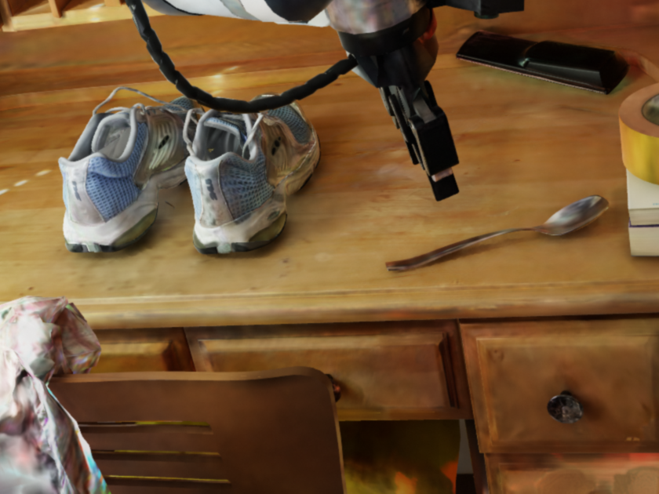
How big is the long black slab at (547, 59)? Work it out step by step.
True span ~ 19.5 cm
Edge pixels: (463, 43), (625, 75)
Span in pixels = sqrt((625 - 463)**2 + (75 - 43)**2) = 165 px
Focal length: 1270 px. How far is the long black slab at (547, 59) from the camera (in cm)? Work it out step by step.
Distance = focal length * true span / span in pixels = 1270 * 19.5 / 165 = 150.1 cm
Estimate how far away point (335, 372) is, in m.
1.17
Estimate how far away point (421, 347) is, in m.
1.14
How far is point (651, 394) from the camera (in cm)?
109.6
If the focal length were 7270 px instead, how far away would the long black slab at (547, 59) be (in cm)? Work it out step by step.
Distance = focal length * true span / span in pixels = 7270 * 19.5 / 165 = 859.2 cm
